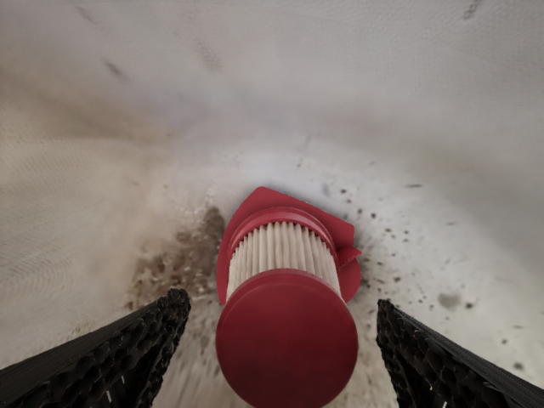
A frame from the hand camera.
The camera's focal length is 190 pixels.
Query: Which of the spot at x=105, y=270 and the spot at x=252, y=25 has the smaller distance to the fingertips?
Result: spot at x=252, y=25
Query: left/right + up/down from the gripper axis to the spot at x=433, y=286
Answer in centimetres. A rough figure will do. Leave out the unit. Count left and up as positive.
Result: -13, -4
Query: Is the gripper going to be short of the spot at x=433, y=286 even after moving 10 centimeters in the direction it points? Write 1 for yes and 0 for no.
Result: 0
